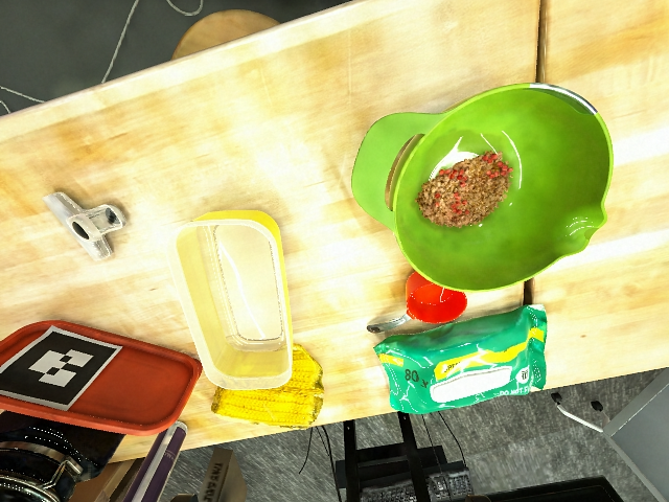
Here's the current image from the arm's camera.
Assess if the red rectangular tray located at <133, 372> is at a larger distance from the camera than pixel <598, 86>.
Answer:
Yep.
Which one's further back, the red measuring cup located at <430, 309> or the green bowl located at <514, 250>? Tell me briefly.
Answer:
The red measuring cup.
How much distance separates the camera from the yellow container located at <246, 304>? [inches] Tell me briefly.
Answer:
That's 15.3 in.
What's the camera's distance to pixel <469, 142>? [inches] Tell me briefly.
Answer:
Around 11.5 in.
Does pixel <188, 381> appear closer to the camera than pixel <130, 67> in this picture?
Answer:
Yep.
